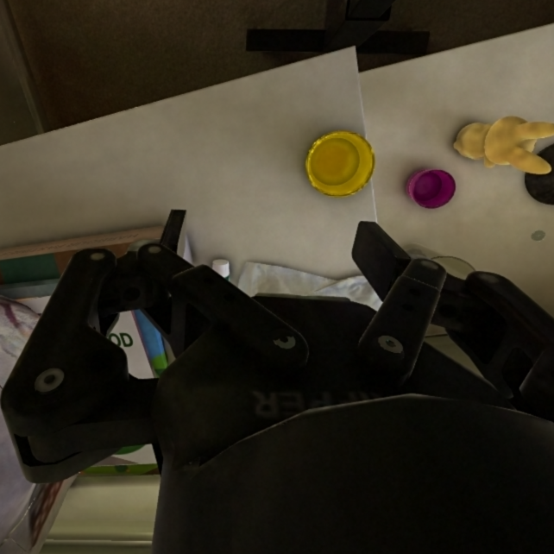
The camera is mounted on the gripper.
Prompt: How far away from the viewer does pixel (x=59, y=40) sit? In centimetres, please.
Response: Looks like 106.1 cm.

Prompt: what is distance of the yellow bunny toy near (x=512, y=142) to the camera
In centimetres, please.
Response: Its depth is about 42.9 cm.

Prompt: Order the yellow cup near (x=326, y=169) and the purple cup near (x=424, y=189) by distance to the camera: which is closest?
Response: Should be the yellow cup.

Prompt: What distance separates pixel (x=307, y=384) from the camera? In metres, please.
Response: 0.080 m from the camera.

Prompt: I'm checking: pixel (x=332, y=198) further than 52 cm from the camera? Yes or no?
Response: No

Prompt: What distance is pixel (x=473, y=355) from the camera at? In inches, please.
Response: Looks like 5.3 in.

